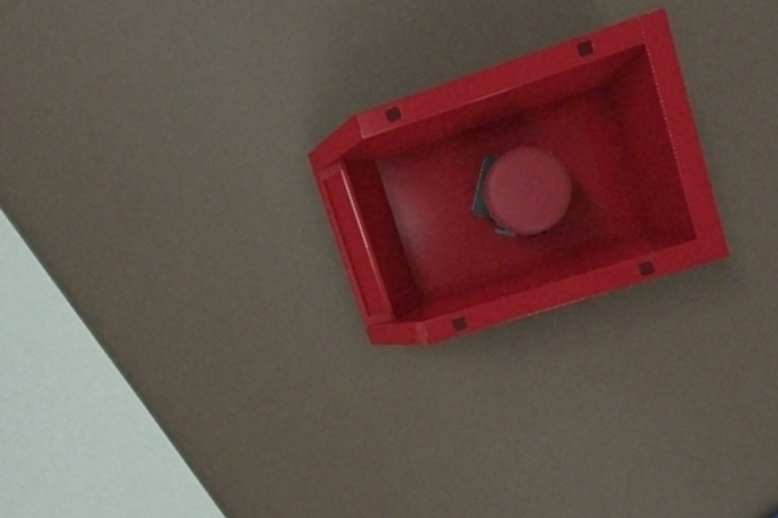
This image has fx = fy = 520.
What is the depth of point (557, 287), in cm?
24.0
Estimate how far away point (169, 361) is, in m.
0.338
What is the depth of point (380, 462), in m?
0.336
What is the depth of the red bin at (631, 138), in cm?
25.2
